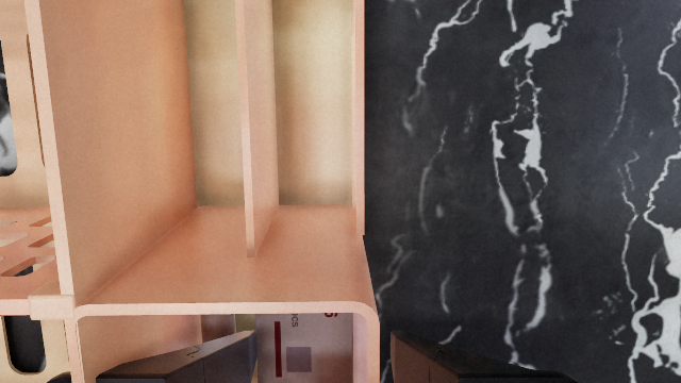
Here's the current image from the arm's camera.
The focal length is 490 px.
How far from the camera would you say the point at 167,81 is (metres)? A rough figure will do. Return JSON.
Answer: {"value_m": 0.15}
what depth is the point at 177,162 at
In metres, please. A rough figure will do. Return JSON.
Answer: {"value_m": 0.16}
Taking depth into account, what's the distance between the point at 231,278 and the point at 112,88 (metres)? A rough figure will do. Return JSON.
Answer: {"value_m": 0.05}
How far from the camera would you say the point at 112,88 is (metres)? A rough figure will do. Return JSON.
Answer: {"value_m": 0.11}
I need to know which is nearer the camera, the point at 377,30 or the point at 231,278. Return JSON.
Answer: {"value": "point at 231,278"}
